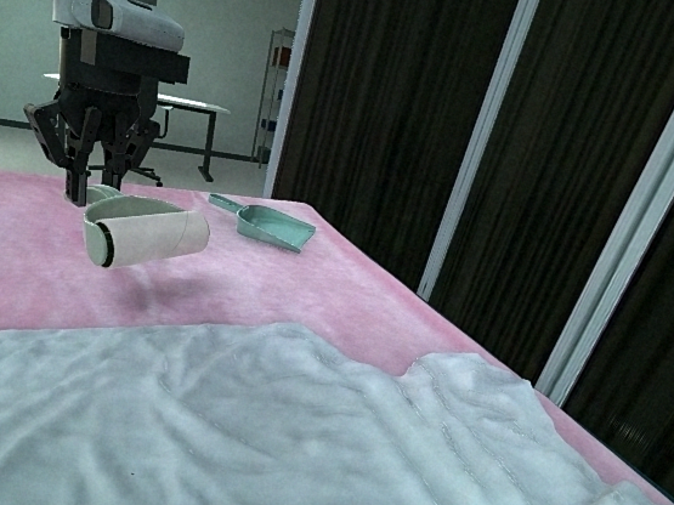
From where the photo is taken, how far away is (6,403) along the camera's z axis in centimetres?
24.6

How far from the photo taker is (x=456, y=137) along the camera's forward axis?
1.109 m

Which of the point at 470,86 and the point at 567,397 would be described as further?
the point at 470,86

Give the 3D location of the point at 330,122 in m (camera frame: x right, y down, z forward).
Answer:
(-0.020, -0.333, 1.024)

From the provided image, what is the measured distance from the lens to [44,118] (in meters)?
0.343

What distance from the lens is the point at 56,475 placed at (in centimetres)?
21.6

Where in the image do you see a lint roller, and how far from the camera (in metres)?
[152, 236], 0.347 metres

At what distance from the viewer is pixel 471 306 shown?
1018 mm

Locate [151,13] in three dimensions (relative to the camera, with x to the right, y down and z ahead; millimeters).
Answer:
(-160, -205, 325)

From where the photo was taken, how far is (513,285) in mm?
893

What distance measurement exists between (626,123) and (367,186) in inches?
21.96

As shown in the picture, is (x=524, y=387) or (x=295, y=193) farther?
(x=295, y=193)

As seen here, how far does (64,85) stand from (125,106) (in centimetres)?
6.0

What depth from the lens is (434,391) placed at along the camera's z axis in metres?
0.378

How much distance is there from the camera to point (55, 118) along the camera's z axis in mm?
356

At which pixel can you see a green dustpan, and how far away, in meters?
(284,230), 0.747 meters

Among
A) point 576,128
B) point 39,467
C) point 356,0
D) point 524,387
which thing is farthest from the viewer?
point 356,0

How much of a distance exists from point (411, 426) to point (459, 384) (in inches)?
3.52

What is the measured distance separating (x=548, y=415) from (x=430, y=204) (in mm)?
832
